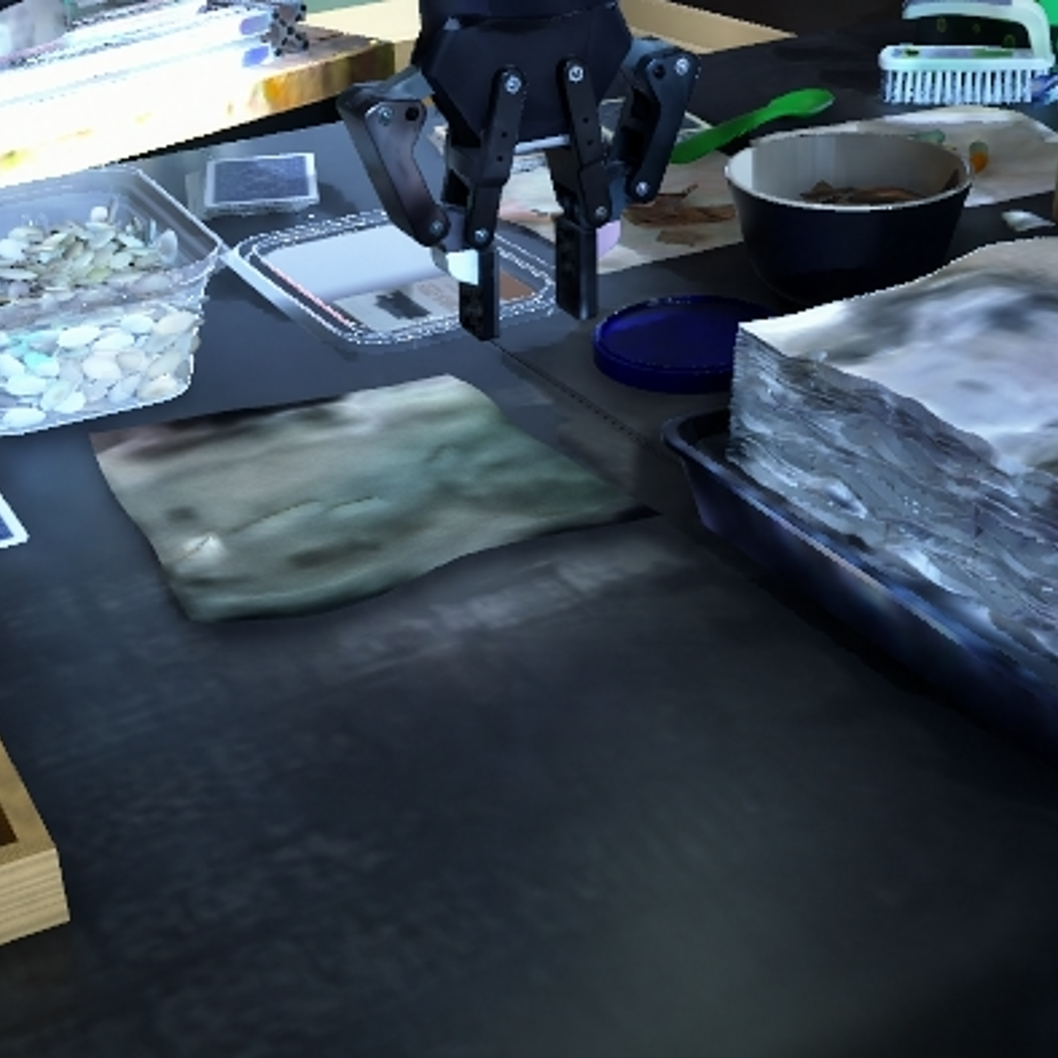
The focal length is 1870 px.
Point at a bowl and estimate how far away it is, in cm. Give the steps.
Pixel: (895, 234)
Edge pixels: (744, 236), (974, 176)
Span in pixels = sqrt((974 - 744)^2 + (236 - 176)^2) = 238 px
True span ≈ 10.6 cm
Depth = focal length * true span / span in pixels = 1870 * 10.6 / 238 = 83.3 cm
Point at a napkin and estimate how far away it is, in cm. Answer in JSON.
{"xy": [457, 476], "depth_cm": 73.9}
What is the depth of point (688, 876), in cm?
52.0
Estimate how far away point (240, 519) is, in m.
0.716
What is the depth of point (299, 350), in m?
0.870
